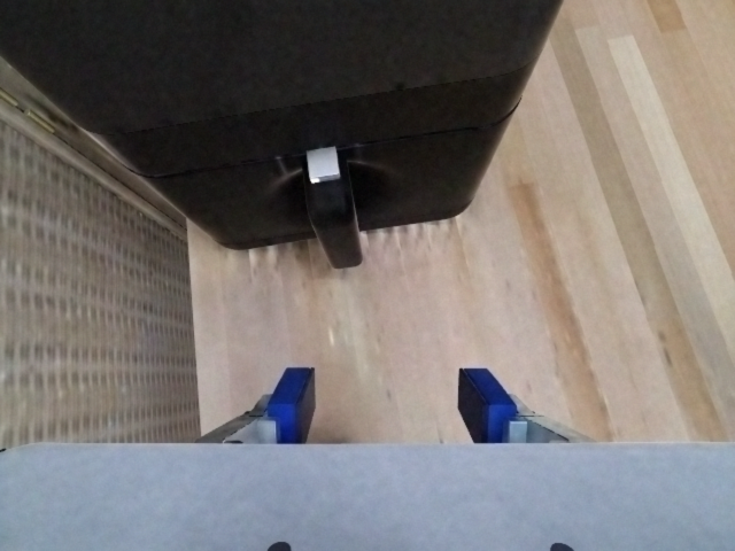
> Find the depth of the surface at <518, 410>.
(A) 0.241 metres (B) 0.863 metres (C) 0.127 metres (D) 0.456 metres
C
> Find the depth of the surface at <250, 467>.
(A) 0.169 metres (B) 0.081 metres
B
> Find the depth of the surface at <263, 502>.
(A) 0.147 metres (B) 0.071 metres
B
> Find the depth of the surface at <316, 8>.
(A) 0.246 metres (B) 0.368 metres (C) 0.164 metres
C
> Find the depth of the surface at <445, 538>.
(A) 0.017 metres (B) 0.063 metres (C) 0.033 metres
B
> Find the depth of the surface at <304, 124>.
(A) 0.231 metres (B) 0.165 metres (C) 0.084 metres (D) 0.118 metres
A
